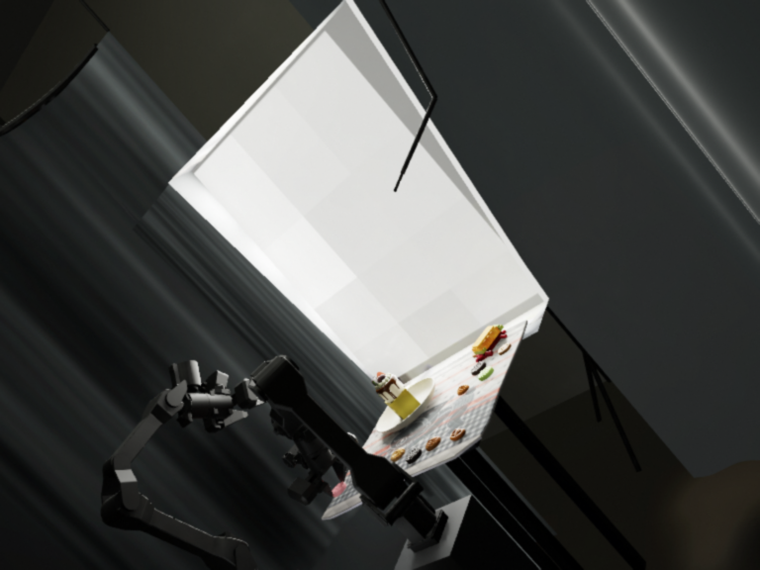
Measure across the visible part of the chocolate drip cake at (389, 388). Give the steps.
True size ≈ 7.3 cm
Endpoints: (377, 376), (397, 396)
Size in the image = √((397 − 377)² + (396 − 376)²) = 28 px
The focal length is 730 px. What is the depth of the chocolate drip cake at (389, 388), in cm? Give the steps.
Distance = focal length × true size / size in the image = 730 × 7.3 / 28 = 190.3 cm
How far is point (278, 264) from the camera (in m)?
2.162
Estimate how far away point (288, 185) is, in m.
2.017
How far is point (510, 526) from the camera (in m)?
2.041
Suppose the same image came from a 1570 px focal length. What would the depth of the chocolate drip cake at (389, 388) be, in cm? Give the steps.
Distance = focal length × true size / size in the image = 1570 × 7.3 / 28 = 409.3 cm
